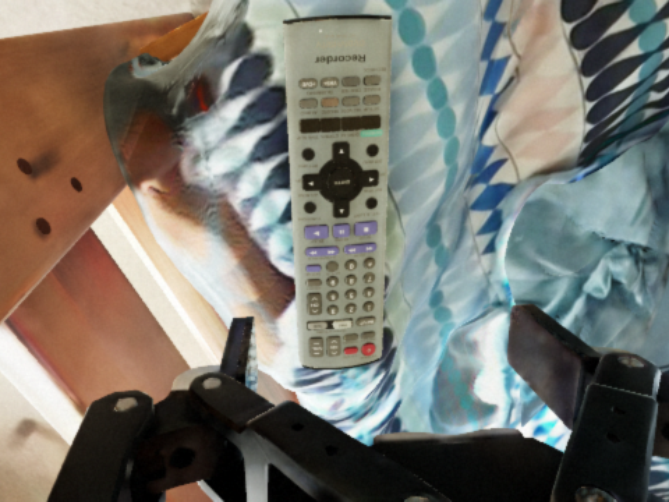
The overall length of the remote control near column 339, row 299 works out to 190 mm.
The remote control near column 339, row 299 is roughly 50 mm across.
